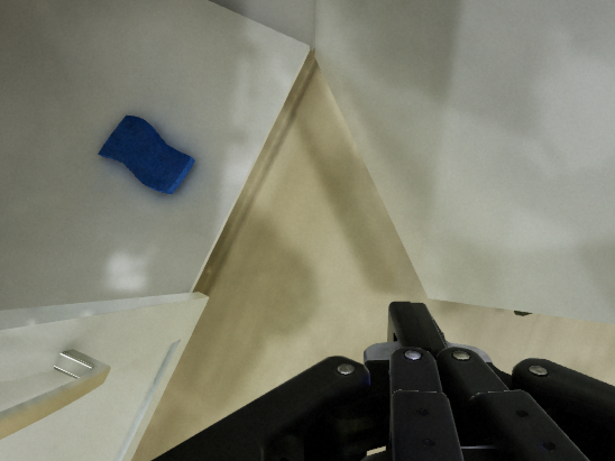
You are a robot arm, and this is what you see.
| camera range to the spot at pixel (598, 44) | 19.6 cm |
| the spot at pixel (3, 17) observed depth | 71.9 cm |
| spatial distance the blue sponge located at (156, 155) to the spot at pixel (3, 17) | 32.8 cm |
